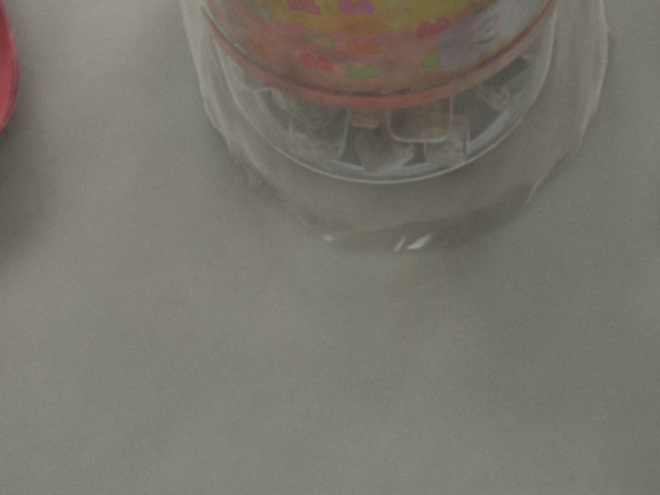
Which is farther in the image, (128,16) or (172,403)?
(128,16)

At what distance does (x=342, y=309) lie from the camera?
4.322 feet

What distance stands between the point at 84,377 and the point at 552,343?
17.4cm

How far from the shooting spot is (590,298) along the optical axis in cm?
131.3

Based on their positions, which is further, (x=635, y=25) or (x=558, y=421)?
(x=635, y=25)

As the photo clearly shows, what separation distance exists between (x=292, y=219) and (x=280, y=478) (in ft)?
0.362

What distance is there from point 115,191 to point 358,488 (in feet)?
0.525

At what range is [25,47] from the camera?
138.9 cm

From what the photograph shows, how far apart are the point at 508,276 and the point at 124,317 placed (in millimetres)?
144

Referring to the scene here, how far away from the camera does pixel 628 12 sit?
4.523ft

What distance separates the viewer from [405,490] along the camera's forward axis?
4.188 feet

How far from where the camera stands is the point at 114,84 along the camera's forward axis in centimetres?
137.7

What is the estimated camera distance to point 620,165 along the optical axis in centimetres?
134.2

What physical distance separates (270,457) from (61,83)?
188 millimetres

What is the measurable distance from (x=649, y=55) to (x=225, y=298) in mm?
193

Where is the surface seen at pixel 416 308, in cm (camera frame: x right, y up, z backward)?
(3.2, -2.3, -131.6)

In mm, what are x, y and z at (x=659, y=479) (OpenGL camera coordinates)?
(119, -84, -1272)

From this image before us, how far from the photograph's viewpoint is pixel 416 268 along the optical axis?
1.325 metres

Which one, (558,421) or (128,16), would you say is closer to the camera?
(558,421)

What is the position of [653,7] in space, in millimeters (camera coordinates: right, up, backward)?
(126, 94, -1379)

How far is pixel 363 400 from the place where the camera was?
129.7 cm
